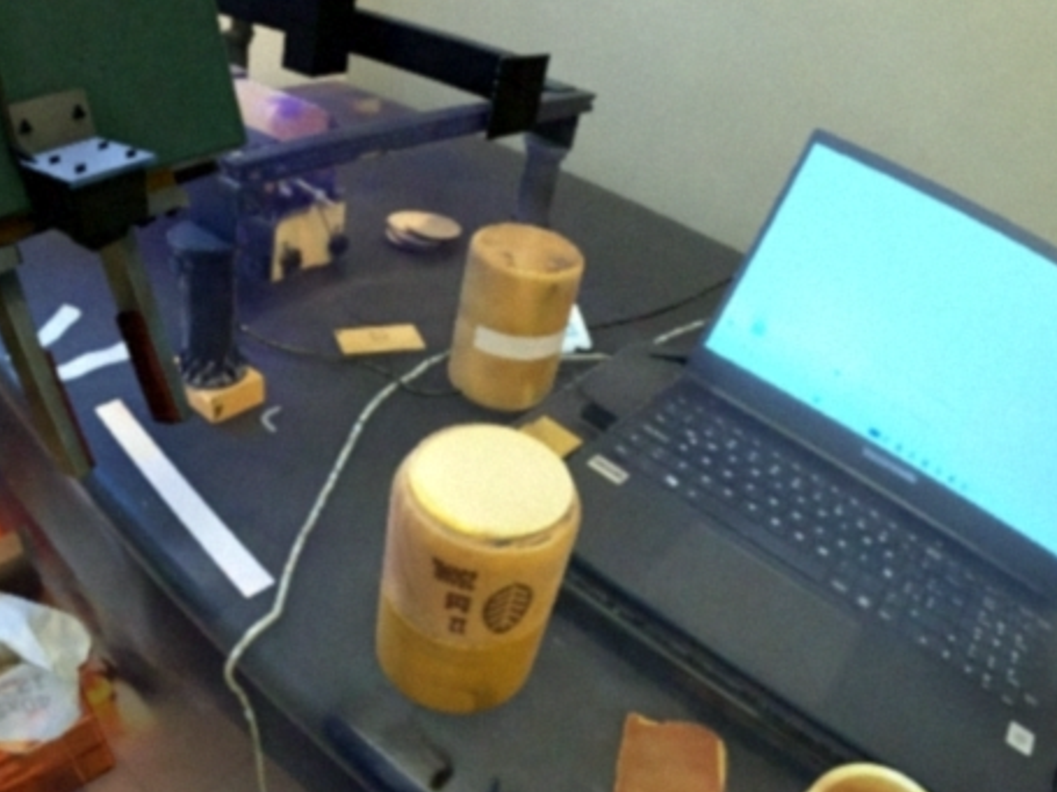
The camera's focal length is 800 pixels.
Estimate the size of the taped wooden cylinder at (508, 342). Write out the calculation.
Actual size ≈ 14.0 cm
Opposite edges: (495, 408), (531, 228)
Apparent size = √((531 − 495)² + (408 − 228)²) = 184 px
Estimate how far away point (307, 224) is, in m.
0.70
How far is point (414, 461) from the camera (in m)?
0.35
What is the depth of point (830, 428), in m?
0.59
